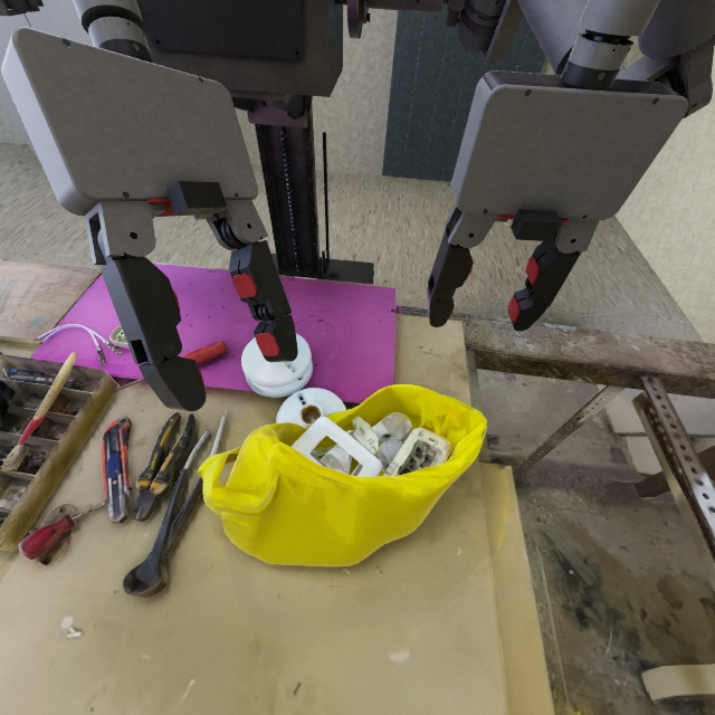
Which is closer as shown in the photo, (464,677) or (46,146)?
(46,146)

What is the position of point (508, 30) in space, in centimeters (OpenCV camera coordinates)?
(23.6, -51.0, 53.7)

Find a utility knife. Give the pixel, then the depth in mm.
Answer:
[115,463], 488 mm

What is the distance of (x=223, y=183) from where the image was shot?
35.1cm

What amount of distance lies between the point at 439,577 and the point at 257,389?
37.2 cm

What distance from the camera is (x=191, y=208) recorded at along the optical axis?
300 millimetres

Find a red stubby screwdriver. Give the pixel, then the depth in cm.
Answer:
[29, 549], 40.9 cm

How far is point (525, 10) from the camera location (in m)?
0.453

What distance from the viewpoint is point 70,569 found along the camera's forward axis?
422mm

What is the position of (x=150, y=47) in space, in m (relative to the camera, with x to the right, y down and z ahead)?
(-0.330, -0.493, 0.547)

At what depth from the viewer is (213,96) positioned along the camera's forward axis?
34.5cm

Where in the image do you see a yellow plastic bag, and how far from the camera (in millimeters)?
[289,507], 368 millimeters

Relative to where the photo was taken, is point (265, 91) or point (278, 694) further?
point (265, 91)

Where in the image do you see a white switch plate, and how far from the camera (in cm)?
[365,461], 45.6 cm

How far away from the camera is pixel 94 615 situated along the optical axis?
39.6cm

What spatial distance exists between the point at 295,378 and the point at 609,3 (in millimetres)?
498

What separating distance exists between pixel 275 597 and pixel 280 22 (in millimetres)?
787

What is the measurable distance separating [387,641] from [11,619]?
16.83 inches

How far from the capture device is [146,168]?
293 millimetres

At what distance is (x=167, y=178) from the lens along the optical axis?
30.6 centimetres
